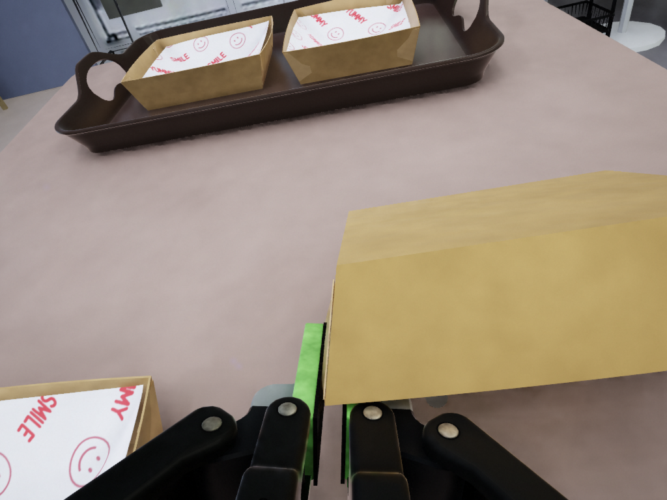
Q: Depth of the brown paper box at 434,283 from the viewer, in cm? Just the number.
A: 11.7
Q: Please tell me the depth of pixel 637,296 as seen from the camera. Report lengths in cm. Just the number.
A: 11.2
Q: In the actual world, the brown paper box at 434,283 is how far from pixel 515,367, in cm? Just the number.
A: 2.9
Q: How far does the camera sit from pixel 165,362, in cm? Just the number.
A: 22.5
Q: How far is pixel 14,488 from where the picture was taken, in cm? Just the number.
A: 18.1
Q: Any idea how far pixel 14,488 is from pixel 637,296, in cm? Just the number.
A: 23.0
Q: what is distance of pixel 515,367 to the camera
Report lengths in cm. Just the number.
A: 11.3
